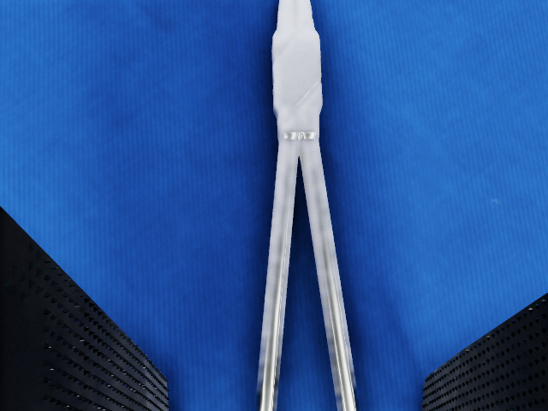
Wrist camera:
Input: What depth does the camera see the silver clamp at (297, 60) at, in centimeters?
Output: 10.7 cm
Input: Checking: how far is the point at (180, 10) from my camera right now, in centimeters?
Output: 11.5 cm
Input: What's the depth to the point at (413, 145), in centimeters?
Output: 11.0 cm
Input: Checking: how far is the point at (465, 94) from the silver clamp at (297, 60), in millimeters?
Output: 35 mm
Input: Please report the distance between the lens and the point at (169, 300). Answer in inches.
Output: 4.0 in
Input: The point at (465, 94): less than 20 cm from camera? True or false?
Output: true
